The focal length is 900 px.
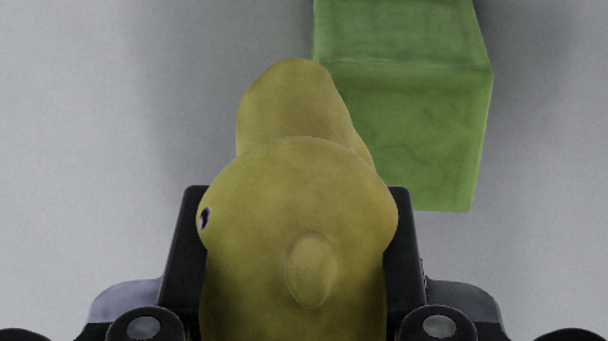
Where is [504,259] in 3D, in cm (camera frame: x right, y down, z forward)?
(8.4, 3.7, 37.3)

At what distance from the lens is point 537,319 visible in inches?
15.43

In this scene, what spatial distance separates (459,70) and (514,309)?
160mm

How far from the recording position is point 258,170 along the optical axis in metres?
0.156

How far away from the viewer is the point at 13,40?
0.326 m

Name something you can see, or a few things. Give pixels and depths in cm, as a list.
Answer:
- yellow toy animal (267, 229): 14.9 cm

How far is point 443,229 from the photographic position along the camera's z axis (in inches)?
14.41

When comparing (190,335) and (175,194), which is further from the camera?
(175,194)

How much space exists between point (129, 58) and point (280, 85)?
13.7 centimetres

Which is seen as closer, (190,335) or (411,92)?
(190,335)

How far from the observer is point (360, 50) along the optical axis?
0.275 metres

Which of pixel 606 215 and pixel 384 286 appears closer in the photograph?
pixel 384 286

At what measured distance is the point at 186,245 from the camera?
0.158 metres

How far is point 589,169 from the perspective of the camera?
346 mm

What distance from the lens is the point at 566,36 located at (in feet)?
1.034

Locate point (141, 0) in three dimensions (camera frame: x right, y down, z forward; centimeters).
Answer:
(-5.7, -6.0, 31.5)

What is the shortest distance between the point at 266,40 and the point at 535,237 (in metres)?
0.139

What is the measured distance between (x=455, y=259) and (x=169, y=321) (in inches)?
9.91
